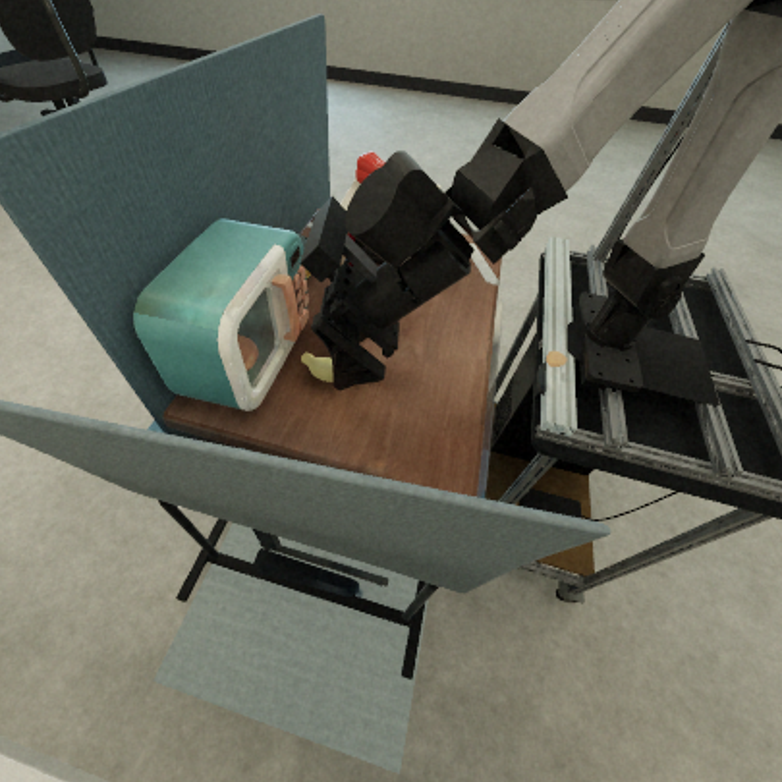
Operator: Ignore everything else; how wide is the toy microwave at pixel (242, 280)? Reply in plain English.
Robot: Width-wise, the toy microwave at pixel (242, 280) comes in at 179 mm.
